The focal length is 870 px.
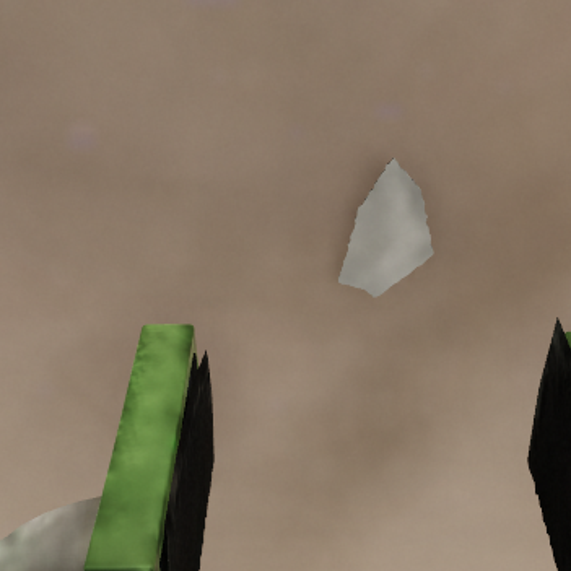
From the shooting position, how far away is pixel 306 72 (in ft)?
0.386

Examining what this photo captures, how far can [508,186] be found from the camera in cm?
12.8

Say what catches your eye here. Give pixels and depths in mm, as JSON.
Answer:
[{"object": "pale scrap", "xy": [384, 218], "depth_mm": 130}]

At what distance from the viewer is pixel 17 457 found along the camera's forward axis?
0.165 m

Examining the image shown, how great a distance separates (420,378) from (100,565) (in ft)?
0.270

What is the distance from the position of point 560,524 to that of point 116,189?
0.076m

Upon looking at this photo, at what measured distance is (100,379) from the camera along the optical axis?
152 millimetres

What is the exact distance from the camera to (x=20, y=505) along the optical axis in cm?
17.3

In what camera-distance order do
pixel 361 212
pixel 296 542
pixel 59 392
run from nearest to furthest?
pixel 361 212, pixel 59 392, pixel 296 542

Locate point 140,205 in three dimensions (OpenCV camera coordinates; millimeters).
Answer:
(-22, -12, 131)

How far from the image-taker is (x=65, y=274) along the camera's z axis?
13.9 cm

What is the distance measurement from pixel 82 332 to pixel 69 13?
5.5cm

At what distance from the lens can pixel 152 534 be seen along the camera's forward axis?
0.272 feet

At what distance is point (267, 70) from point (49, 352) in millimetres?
63

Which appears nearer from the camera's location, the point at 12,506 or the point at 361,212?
the point at 361,212

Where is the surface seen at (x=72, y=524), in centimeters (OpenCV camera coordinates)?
(-2.1, 2.4, 8.9)

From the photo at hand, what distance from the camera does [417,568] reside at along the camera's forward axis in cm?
18.4
